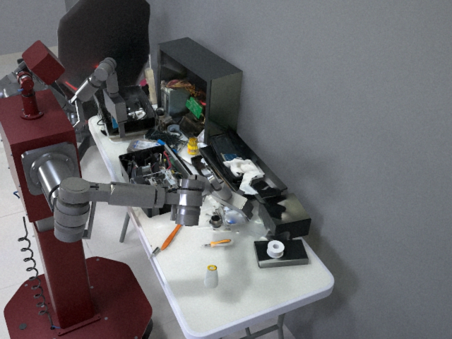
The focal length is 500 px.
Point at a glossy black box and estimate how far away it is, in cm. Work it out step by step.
Position in the image: (286, 215)
Opposite edges: (262, 222), (306, 211)
Apparent size = √((306 - 262)² + (222 - 211)²) = 45 px
True size ≈ 16.8 cm
Depth = focal length · true size / apparent size = 500 · 16.8 / 45 = 186.7 cm
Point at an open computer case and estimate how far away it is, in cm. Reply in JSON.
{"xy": [210, 82], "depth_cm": 200.0}
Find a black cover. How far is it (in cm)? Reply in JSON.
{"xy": [239, 147], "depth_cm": 207.2}
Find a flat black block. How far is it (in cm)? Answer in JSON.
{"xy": [299, 253], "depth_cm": 173.5}
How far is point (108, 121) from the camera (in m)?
2.35
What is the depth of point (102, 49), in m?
2.60
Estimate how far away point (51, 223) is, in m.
1.63
